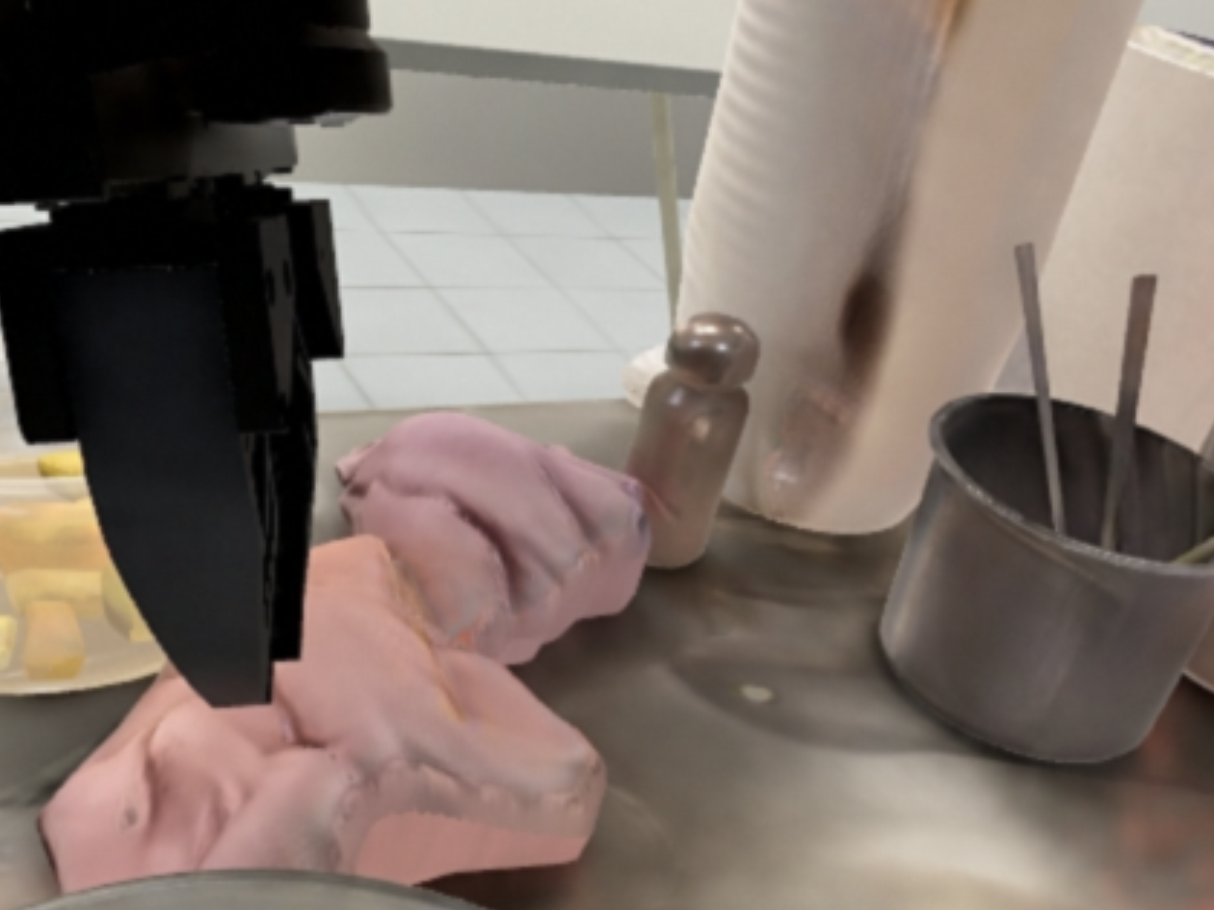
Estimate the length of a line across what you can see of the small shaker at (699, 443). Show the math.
True size ~ 3.8 cm
Edge pixels: (636, 423), (734, 455)
Size in the image = sqrt((734 - 636)**2 + (455 - 423)**2) = 103 px
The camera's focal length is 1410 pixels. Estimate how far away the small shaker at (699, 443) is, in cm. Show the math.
Depth = focal length * true size / size in the image = 1410 * 3.8 / 103 = 52.0 cm
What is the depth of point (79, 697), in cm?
40.8
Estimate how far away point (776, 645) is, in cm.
51.2
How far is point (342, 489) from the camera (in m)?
0.535
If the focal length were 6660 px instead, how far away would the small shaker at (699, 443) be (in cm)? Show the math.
Depth = focal length * true size / size in the image = 6660 * 3.8 / 103 = 245.7 cm
